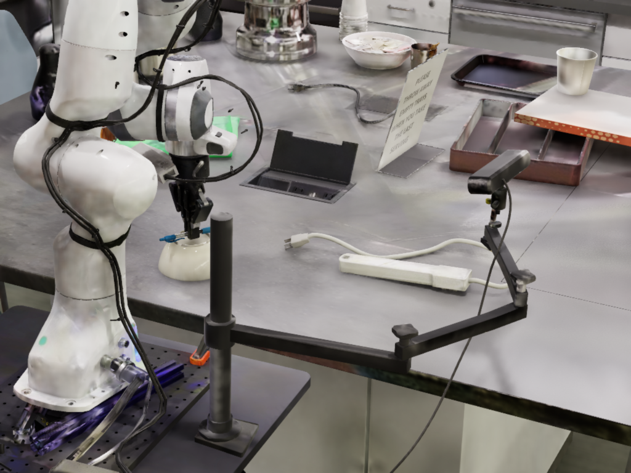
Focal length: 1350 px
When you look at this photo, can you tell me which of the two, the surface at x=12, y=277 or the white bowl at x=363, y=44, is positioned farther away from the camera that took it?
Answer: The white bowl at x=363, y=44
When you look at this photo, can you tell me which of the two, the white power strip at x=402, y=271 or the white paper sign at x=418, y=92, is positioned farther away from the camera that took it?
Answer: The white paper sign
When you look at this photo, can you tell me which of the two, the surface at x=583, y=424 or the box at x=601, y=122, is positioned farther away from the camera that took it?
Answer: The box at x=601, y=122
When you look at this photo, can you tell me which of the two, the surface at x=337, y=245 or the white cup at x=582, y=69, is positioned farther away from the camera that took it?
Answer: The white cup at x=582, y=69
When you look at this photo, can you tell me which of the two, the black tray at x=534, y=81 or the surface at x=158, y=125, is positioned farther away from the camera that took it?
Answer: The black tray at x=534, y=81
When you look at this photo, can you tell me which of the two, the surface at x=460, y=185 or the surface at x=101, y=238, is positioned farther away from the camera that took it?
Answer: The surface at x=460, y=185
